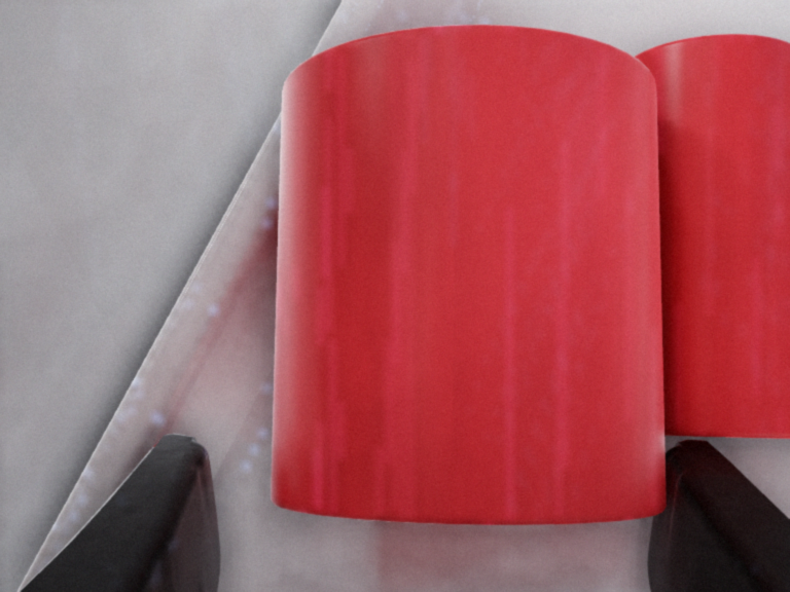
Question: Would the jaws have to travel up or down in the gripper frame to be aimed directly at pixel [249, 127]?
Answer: up

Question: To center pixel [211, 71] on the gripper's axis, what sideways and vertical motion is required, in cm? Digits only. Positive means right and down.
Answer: -3.3, -4.0

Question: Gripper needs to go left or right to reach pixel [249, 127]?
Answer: left

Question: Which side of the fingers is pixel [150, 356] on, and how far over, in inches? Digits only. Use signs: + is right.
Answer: -1.5

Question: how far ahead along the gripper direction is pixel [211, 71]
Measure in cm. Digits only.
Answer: 5.2

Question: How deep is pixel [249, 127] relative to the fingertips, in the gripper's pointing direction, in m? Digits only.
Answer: 0.047

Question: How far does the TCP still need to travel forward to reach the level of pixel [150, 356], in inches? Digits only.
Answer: 0.7

